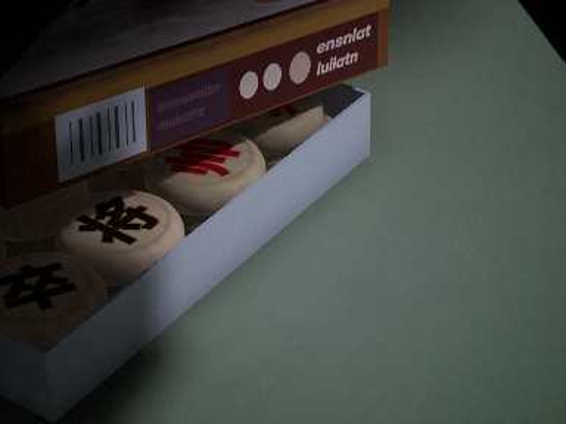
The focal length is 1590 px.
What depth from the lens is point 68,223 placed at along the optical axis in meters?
0.328

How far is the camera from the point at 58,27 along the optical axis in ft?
1.097

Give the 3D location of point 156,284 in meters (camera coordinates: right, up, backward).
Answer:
(-0.025, -0.015, -0.319)

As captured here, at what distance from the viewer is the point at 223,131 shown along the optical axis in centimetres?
35.5

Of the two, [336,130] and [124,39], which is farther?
[336,130]

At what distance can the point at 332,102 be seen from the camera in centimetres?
37.5

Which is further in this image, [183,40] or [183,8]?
[183,8]

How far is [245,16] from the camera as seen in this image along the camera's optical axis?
34.1 centimetres

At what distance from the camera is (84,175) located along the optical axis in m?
0.301

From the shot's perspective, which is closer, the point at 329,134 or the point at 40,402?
the point at 40,402

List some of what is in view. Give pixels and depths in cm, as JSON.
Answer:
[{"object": "white tray box", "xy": [211, 253], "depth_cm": 33.2}]

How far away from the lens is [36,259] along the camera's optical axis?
31.8 centimetres

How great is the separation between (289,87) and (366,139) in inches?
1.46

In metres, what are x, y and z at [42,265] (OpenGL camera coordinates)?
(-0.048, -0.011, -0.316)

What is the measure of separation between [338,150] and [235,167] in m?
0.031

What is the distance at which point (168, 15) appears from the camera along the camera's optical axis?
0.342m

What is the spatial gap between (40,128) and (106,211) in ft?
0.147
